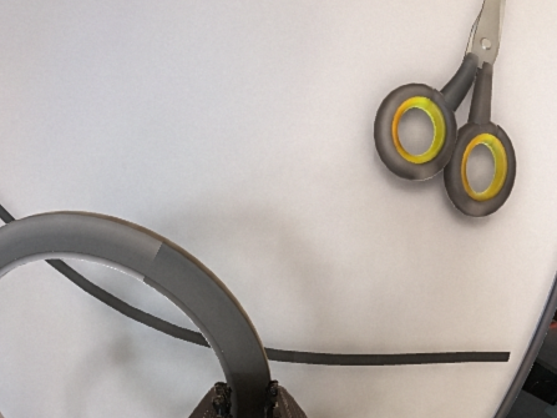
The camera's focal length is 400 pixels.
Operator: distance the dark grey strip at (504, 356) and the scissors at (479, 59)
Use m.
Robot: Approximately 0.139 metres.
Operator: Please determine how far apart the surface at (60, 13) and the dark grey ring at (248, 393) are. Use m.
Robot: About 0.185 metres.
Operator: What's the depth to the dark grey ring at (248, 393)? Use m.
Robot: The camera is 0.089 metres from the dark grey ring at (248, 393).
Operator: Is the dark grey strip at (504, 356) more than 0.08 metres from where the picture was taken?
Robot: Yes.
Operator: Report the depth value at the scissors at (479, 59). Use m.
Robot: Roughly 0.157 metres from the viewpoint.
